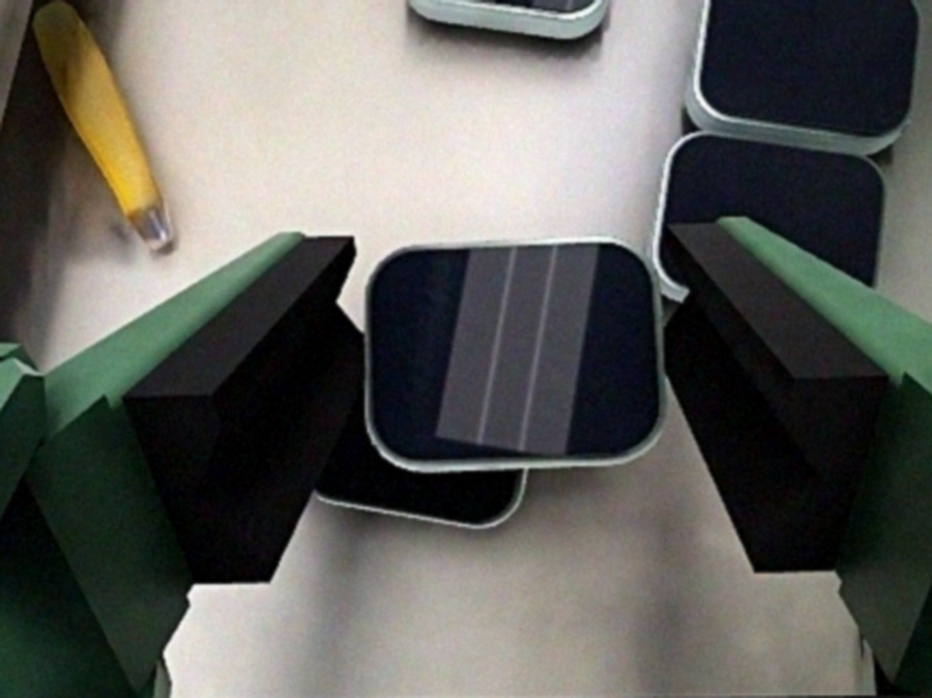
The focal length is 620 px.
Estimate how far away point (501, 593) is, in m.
0.136
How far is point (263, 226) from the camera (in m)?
0.146
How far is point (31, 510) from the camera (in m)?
0.042
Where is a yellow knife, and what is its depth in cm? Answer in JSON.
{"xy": [102, 95], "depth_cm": 14.4}
